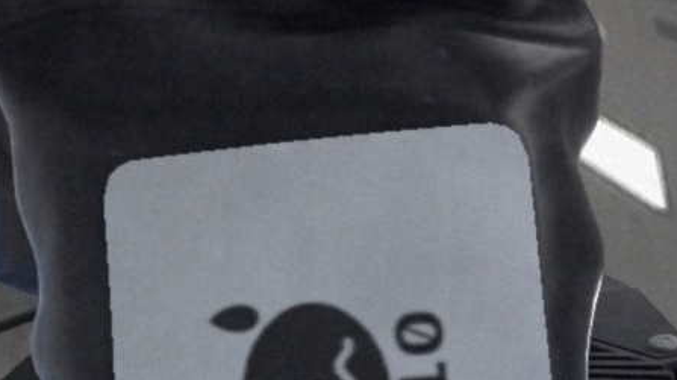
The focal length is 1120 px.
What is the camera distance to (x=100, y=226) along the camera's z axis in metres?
0.145

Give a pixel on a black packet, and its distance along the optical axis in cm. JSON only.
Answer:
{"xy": [265, 362], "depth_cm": 13.7}

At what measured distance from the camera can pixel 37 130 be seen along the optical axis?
15.1 cm

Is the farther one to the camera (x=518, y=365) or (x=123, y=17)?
(x=123, y=17)

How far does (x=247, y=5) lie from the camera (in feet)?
0.514

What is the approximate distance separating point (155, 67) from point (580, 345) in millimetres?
65

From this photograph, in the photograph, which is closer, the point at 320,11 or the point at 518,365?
the point at 518,365

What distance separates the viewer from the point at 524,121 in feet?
0.462

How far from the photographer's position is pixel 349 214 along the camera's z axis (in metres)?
0.138

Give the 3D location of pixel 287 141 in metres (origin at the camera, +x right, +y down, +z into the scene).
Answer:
(-0.006, -0.006, 0.141)

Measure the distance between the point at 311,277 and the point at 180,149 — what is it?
2.4cm

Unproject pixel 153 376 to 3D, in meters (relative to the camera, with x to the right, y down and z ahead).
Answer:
(-0.023, 0.023, 0.140)

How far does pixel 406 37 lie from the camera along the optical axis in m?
0.148

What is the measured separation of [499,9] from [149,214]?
5.4 cm

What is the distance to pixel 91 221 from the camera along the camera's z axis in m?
0.145

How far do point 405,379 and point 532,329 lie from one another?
16 millimetres

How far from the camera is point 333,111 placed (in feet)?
0.460
